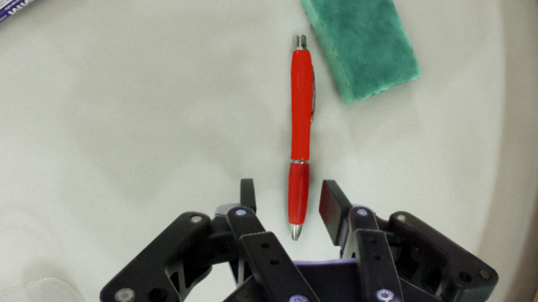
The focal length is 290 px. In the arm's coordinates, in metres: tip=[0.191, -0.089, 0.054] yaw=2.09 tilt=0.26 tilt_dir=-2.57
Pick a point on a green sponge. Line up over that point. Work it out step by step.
Green sponge: pixel (369, 50)
Where the gripper would land: (280, 186)
Offset right in the picture ≈ 0.055 m
Offset up in the picture ≈ 0.091 m
Picture right, in the arm's axes = (cos(yaw), sin(yaw)) = (cos(2.09), sin(2.09)) = (-0.496, 0.868)
Picture up, in the arm's axes = (-sin(yaw), cos(yaw)) = (-0.868, -0.496)
Move = offset right × picture right + offset up × picture up = 0.055 × (-0.496, 0.868) + 0.091 × (-0.868, -0.496) = (-0.106, 0.003) m
New position = tip + move = (0.191, -0.089) + (-0.106, 0.003) = (0.085, -0.086) m
Distance to move = √((-0.106)² + 0.003²) = 0.106 m
Lined up before the move (within 0.02 m)? 0.106 ≥ 0.02, so no
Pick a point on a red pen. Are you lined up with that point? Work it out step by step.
Red pen: pixel (306, 85)
Where the gripper would land: (280, 186)
Offset right in the picture ≈ 0.014 m
Offset up in the picture ≈ 0.065 m
Picture right, in the arm's axes = (cos(yaw), sin(yaw)) = (cos(2.09), sin(2.09)) = (-0.496, 0.868)
Picture up, in the arm's axes = (-sin(yaw), cos(yaw)) = (-0.868, -0.496)
Move = offset right × picture right + offset up × picture up = 0.014 × (-0.496, 0.868) + 0.065 × (-0.868, -0.496) = (-0.063, -0.020) m
New position = tip + move = (0.191, -0.089) + (-0.063, -0.020) = (0.128, -0.109) m
Distance to move = √((-0.063)² + (-0.020)²) = 0.066 m
Lined up (within 0.02 m)? 0.066 ≥ 0.02, so no
